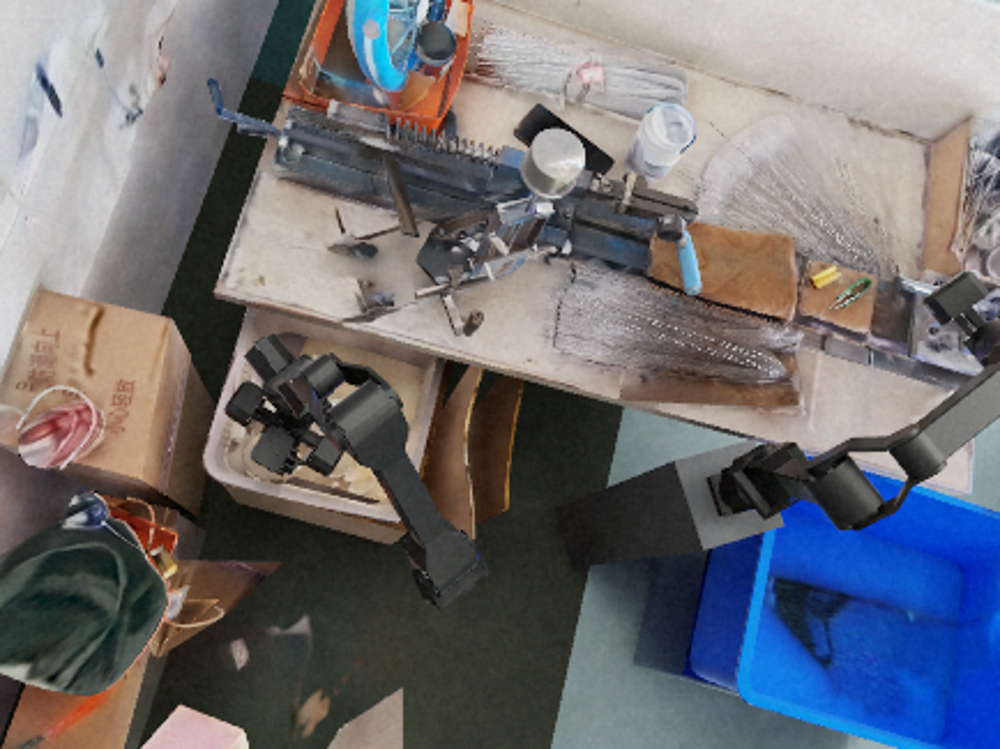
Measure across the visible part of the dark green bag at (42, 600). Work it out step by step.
Physical size: about 23.0 cm
Endpoints: (11, 548), (98, 693)
Size in pixels = sqrt((98 - 11)^2 + (693 - 548)^2) = 169 px
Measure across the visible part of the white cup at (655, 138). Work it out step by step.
Physical size: about 7.8 cm
Endpoints: (638, 128), (681, 155)
Size in pixels = sqrt((681 - 638)^2 + (155 - 128)^2) = 51 px
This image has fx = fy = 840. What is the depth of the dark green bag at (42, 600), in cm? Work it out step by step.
Distance from the camera = focal length * physical size / size in pixels = 840 * 23.0 / 169 = 114.3 cm
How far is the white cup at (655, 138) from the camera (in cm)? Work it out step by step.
Distance from the camera = focal length * physical size / size in pixels = 840 * 7.8 / 51 = 128.5 cm
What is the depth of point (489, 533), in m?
1.891
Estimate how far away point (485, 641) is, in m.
1.838
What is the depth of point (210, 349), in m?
1.883
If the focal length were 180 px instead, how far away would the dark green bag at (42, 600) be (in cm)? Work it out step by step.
Distance from the camera = focal length * physical size / size in pixels = 180 * 23.0 / 169 = 24.5 cm
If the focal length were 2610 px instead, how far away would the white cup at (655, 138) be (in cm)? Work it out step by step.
Distance from the camera = focal length * physical size / size in pixels = 2610 * 7.8 / 51 = 399.2 cm
